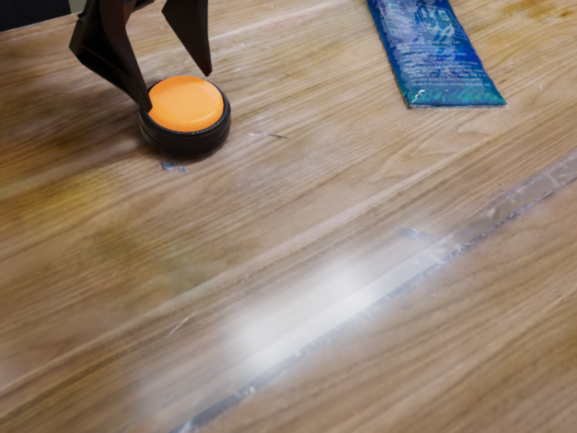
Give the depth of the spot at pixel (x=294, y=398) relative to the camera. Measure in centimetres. 42.5cm.
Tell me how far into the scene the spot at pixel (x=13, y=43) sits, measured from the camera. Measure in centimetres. 61.9cm.
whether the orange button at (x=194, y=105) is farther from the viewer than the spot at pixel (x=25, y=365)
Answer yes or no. Yes.
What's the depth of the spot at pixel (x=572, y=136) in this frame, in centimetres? 64.3cm.
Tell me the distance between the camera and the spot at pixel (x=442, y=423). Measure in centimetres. 42.8cm.
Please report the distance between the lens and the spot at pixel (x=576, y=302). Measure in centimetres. 50.8cm.
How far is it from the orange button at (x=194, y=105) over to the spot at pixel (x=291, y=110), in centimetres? 11.5cm.
